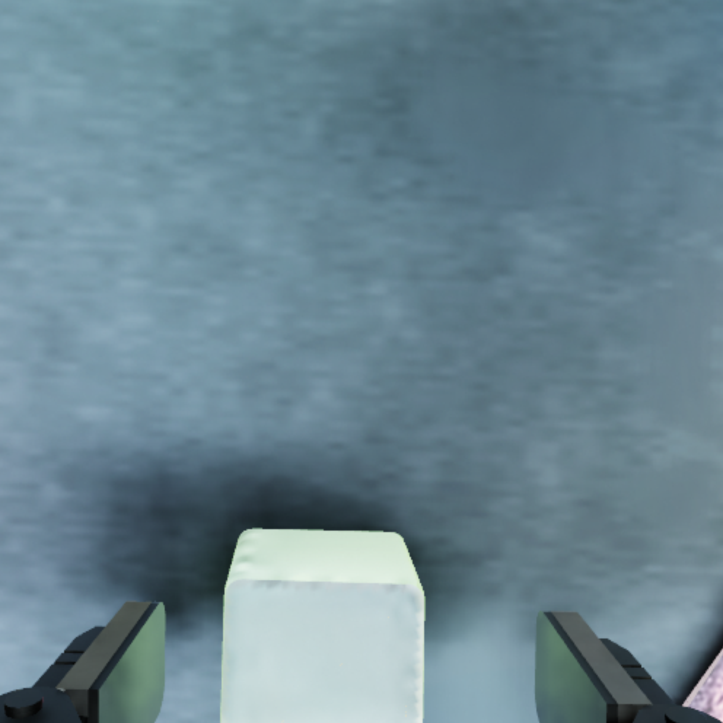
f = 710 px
range to the surface at (585,712) ... 11.5 cm.
the surface at (446,244) z distance from camera ... 15.9 cm.
more remote of the surface at (108,548) and the surface at (550,716) ... The surface at (108,548).
sensor-to-surface at (700,168) distance ... 16.1 cm.
the surface at (524,229) depth value ... 16.0 cm.
measured depth of the surface at (150,99) ... 15.5 cm.
